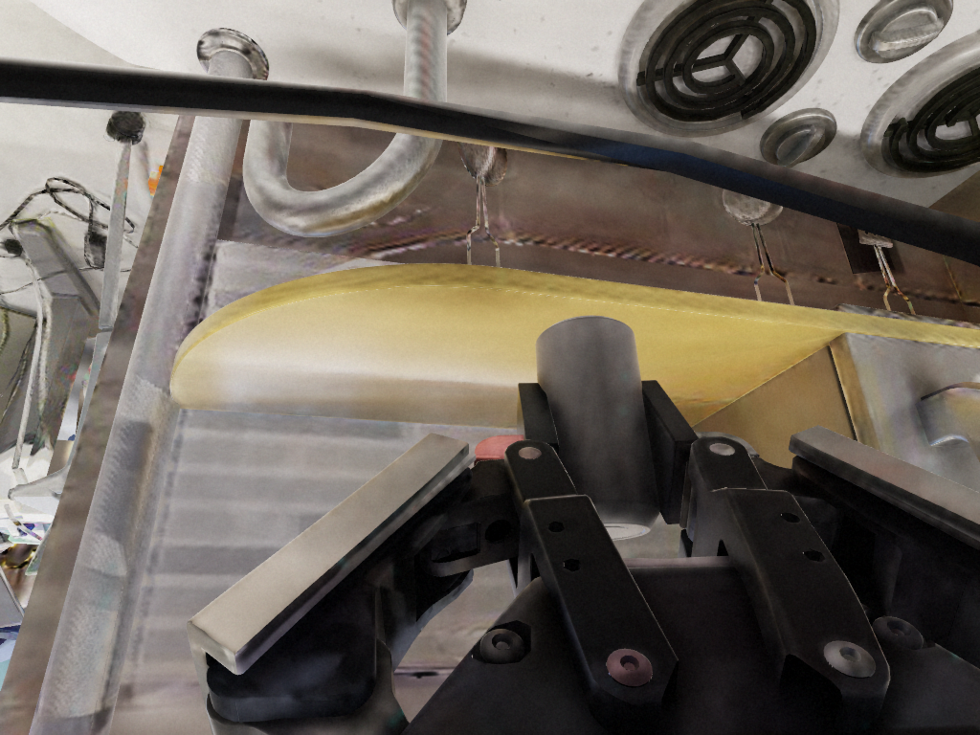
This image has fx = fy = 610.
- quick check: the faucet at pixel [404, 174] left or right of the tool tip
Reply in plain English.
- Going by the photo, left.
- The round strainer at pixel [752, 211]: offset from the fingertips, in the hand frame? In metres, please. Roughly is fine. Reply in plain English.
- About 0.16 metres right, 0.01 metres up and 0.27 metres forward.
- In the wrist view, how should the gripper be shifted to sit in line with the stove knob at pixel [808, 140]? In metres, please. Roughly is fine. Reply in plain English.
- 0.21 metres right and 0.06 metres up, roughly.
- Report the distance the stove knob at pixel [808, 140] lies ahead of the fingertips along the gripper's heading. In metres, please. Roughly is fine. Reply in plain English.
- 0.33 metres ahead.
- Tell me the sideways offset of the hanging ladle at pixel [480, 167] relative to the end effector. In metres, please. Roughly is fine. Reply in plain English.
- It's 0.03 metres left.
- How far is it from the fingertips to the hanging spatula at pixel [883, 243]? In metres, please. Roughly is fine. Reply in plain English.
- Distance is 0.38 metres.
- From the hand camera, give the faucet at pixel [404, 174]'s vertical offset from the gripper centerline. In metres, please. Roughly is fine. Reply in plain English.
- Should be 0.05 metres up.
